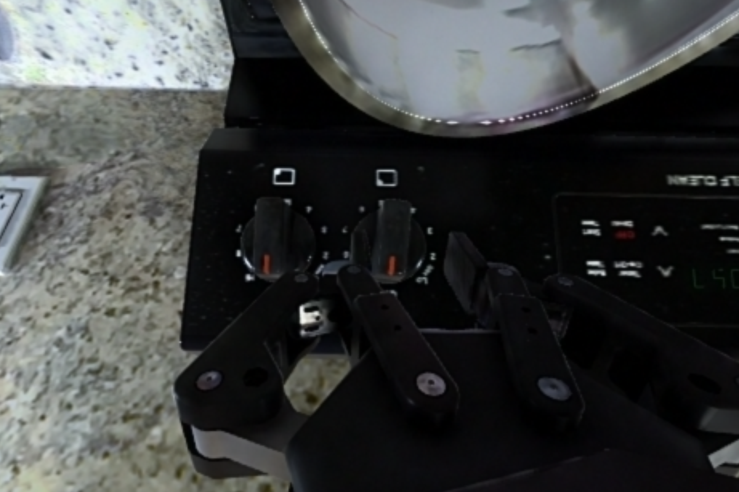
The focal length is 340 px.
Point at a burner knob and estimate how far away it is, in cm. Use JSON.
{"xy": [282, 231], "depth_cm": 20.3}
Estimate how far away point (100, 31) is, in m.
0.381
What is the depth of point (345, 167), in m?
0.250
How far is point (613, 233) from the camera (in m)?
0.241
